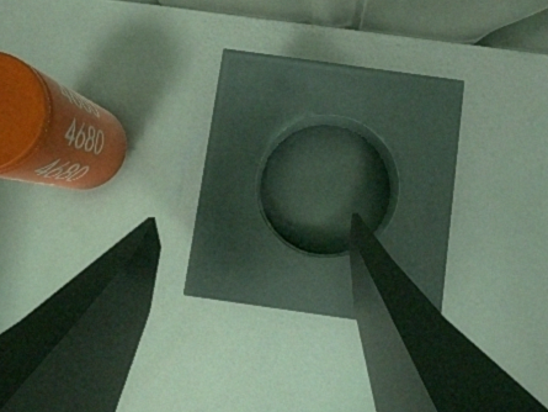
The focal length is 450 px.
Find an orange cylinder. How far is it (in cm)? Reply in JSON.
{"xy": [21, 120], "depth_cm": 16.4}
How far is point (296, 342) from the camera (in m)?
0.232
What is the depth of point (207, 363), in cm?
23.1
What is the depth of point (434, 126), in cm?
16.3
